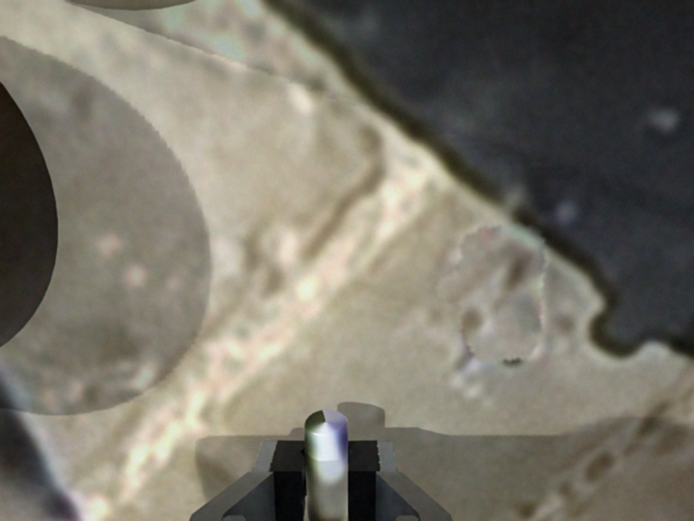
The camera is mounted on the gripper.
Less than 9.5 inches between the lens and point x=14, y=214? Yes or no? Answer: Yes.
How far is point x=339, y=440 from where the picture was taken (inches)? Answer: The camera is 4.8 inches from point x=339, y=440.
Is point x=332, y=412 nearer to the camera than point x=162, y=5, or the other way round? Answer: Point x=162, y=5 is the nearer one.
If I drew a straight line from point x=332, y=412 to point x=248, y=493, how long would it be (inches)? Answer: Estimated: 1.3 inches.
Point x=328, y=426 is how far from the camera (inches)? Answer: It's 4.9 inches away.
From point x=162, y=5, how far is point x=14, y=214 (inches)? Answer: Just about 2.6 inches.
